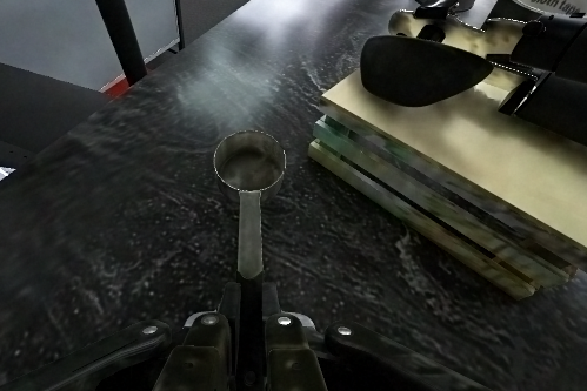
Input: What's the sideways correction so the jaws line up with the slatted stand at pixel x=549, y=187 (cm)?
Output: right 14.9cm
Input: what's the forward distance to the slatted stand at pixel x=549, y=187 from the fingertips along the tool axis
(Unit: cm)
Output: approx. 0.6cm
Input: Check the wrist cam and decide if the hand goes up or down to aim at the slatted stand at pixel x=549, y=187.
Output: up
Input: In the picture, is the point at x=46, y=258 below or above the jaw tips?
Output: above
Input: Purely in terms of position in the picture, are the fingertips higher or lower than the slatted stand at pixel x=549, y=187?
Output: lower
